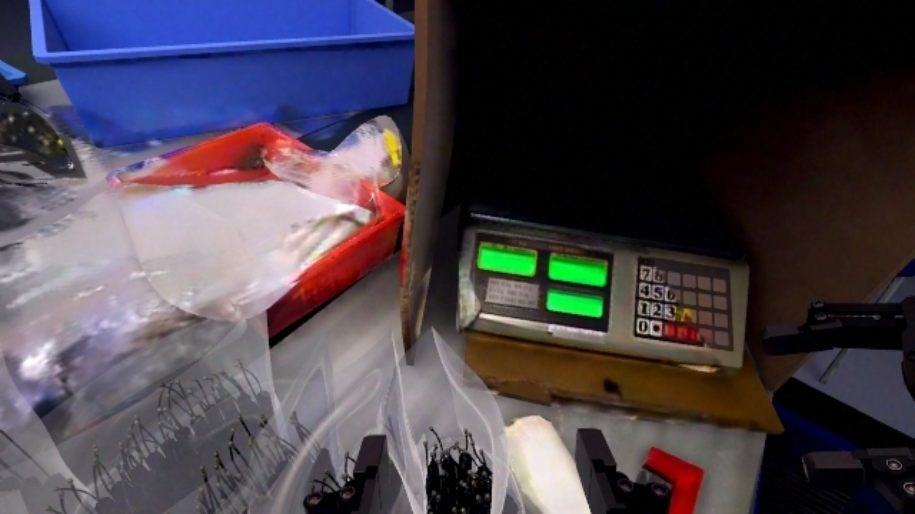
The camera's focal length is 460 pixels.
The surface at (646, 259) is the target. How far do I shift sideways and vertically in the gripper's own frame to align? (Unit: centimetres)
right 21.0 cm; down 5.8 cm
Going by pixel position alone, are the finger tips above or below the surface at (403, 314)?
below
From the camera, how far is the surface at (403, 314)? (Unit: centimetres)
approx. 42.9 cm
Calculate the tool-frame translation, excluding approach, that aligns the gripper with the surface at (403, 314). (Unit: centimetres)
left 5.9 cm; down 7.0 cm
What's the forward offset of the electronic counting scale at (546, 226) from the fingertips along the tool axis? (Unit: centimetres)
approx. 36.6 cm
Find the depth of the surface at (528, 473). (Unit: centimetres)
approx. 39.5 cm
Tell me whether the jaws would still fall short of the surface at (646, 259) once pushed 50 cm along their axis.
no
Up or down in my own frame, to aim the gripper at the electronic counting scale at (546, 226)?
down
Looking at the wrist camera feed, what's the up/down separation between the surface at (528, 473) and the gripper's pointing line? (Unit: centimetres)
down 18.2 cm
